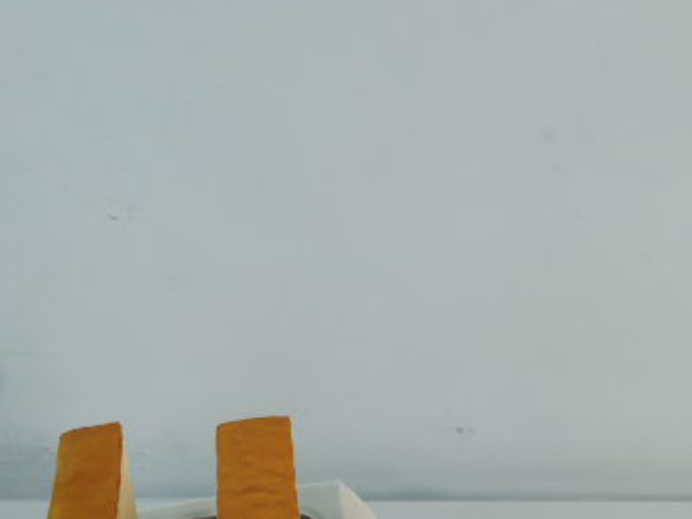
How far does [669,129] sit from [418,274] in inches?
4.72

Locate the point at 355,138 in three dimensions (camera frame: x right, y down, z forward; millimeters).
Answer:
(3, -53, 408)

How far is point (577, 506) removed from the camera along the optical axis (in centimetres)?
47.0

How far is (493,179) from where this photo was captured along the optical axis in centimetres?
41.0

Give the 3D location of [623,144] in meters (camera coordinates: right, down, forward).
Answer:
(0.112, -0.046, 0.396)

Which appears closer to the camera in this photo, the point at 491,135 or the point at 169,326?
the point at 491,135

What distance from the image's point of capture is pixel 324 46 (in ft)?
1.282

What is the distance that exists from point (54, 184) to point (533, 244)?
0.230 meters

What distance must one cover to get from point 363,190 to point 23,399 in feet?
0.797

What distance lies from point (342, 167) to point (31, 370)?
0.725 feet

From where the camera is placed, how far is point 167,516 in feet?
0.836

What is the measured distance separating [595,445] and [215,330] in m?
0.201

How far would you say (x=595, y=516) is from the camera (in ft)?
1.519

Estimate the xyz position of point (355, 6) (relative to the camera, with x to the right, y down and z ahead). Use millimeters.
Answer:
(2, -102, 382)

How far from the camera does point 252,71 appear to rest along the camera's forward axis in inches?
15.71

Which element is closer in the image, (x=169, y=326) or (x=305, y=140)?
(x=305, y=140)

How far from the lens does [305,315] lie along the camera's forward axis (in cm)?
45.4

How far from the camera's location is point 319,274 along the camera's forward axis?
1.450 ft

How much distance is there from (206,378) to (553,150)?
0.211 metres

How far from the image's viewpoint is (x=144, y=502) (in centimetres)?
51.3
